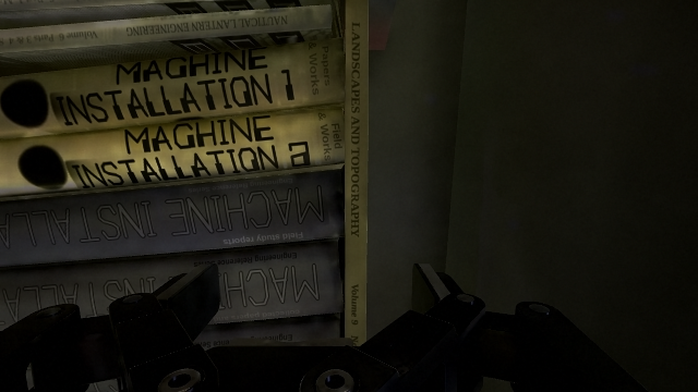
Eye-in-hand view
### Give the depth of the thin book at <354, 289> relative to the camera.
128 mm

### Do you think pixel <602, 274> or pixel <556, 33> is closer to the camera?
pixel <602, 274>

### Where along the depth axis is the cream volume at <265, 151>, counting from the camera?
157 mm

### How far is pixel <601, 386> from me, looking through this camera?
61 mm

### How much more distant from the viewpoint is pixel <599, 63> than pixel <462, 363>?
35 mm

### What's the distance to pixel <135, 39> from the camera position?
140 mm

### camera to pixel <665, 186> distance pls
100 mm

